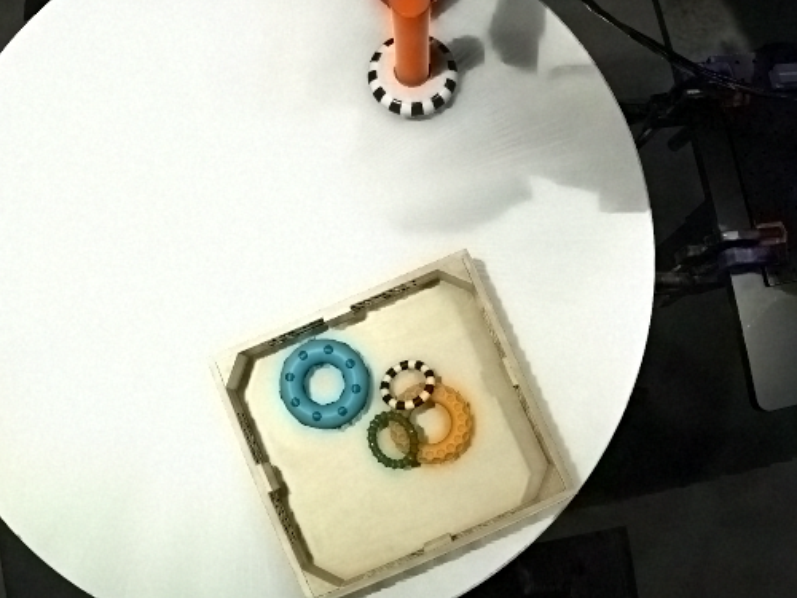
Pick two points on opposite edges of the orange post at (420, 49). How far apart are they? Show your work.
Physical size ≈ 8.6 cm
Edges: (376, 49), (449, 49)
Size in pixels = 449 - 376 = 73 px
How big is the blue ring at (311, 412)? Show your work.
Physical size ≈ 9.6 cm
Edges: (292, 416), (356, 352)
Size in pixels = sqrt((356 - 292)^2 + (416 - 352)^2) = 91 px
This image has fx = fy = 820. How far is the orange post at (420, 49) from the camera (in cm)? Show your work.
Depth = focal length * physical size / size in pixels = 820 * 8.6 / 73 = 96.6 cm
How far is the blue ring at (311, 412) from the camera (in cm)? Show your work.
Depth = focal length * physical size / size in pixels = 820 * 9.6 / 91 = 86.5 cm
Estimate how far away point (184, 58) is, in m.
0.94
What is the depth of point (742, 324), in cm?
93.5
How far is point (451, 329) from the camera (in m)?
0.89
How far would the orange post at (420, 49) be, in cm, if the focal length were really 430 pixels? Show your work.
Depth = focal length * physical size / size in pixels = 430 * 8.6 / 73 = 50.7 cm
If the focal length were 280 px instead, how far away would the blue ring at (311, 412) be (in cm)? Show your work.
Depth = focal length * physical size / size in pixels = 280 * 9.6 / 91 = 29.5 cm
